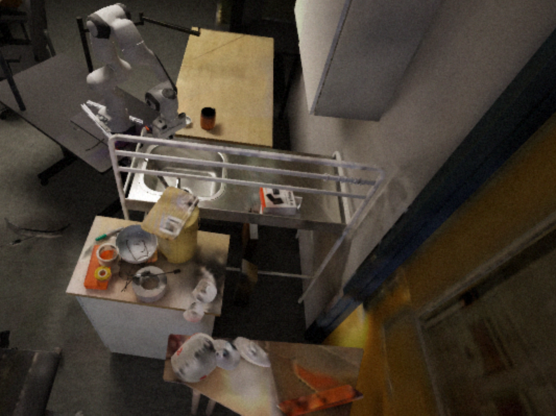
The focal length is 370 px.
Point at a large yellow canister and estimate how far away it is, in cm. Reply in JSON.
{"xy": [179, 247], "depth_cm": 154.3}
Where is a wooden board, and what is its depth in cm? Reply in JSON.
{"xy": [172, 199], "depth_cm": 150.0}
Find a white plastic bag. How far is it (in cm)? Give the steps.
Pixel: (188, 363)
Endpoints: (171, 362), (256, 344)
Span in pixels = sqrt((256 - 171)^2 + (362 - 344)^2) = 87 px
Actual span: about 33.5 cm
Depth = focal length * actual span / span in pixels = 370 * 33.5 / 87 = 142.5 cm
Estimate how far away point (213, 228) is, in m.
2.879
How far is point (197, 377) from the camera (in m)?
1.379
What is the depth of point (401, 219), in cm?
135.5
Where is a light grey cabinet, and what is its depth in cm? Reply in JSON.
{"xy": [312, 39], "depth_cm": 169.7}
